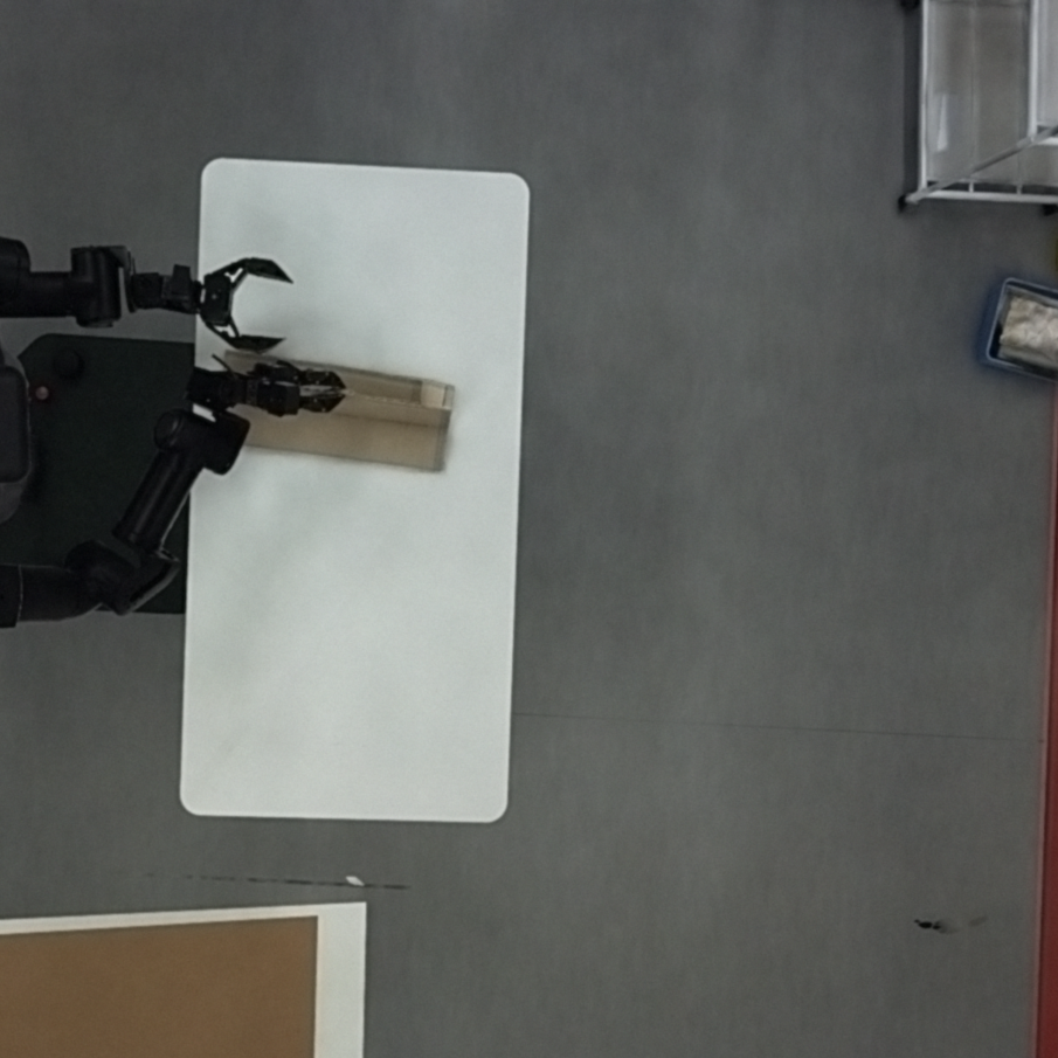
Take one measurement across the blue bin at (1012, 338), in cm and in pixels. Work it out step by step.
True size ≈ 22.7 cm
Edges: (1031, 376), (1055, 289)
Apparent size = √((1055 - 1031)² + (376 - 289)²) = 90 px
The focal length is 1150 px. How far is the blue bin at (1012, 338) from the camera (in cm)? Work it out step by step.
Distance from the camera = focal length · true size / apparent size = 1150 · 22.7 / 90 = 290.1 cm
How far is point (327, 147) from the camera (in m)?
2.889
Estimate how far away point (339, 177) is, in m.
2.097
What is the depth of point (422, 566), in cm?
211.0
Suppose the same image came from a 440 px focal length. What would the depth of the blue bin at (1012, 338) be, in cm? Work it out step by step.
Distance from the camera = focal length · true size / apparent size = 440 · 22.7 / 90 = 111.0 cm
